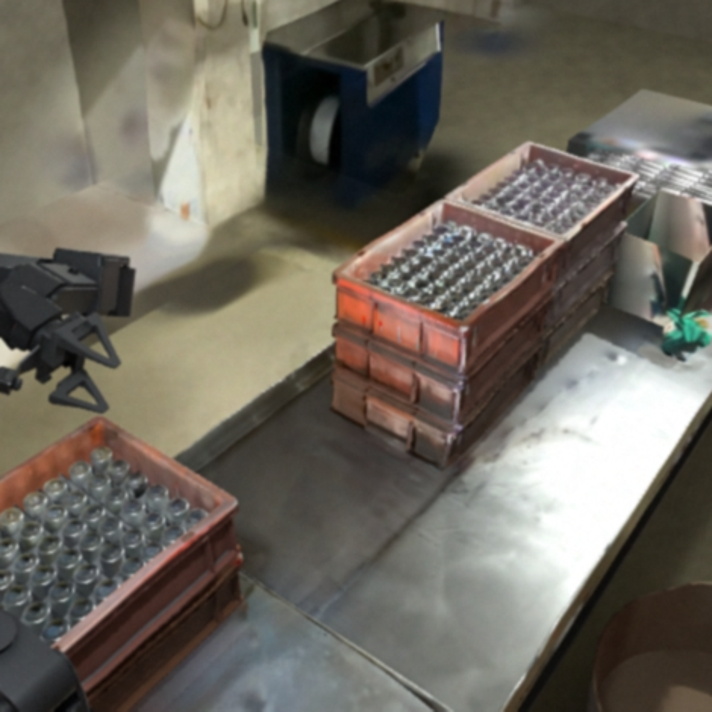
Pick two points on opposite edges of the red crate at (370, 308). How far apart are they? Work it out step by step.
Actual size: about 34.6 cm
Opposite edges: (368, 244), (523, 315)
Size in the image = sqrt((523 - 368)^2 + (315 - 244)^2) = 170 px
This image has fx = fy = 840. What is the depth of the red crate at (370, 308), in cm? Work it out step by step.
Distance = focal length * actual size / size in the image = 840 * 34.6 / 170 = 171.0 cm
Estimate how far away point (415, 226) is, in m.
1.80
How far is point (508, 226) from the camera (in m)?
1.79
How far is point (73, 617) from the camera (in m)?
1.07
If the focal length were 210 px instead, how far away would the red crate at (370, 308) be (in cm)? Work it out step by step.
Distance = focal length * actual size / size in the image = 210 * 34.6 / 170 = 42.7 cm
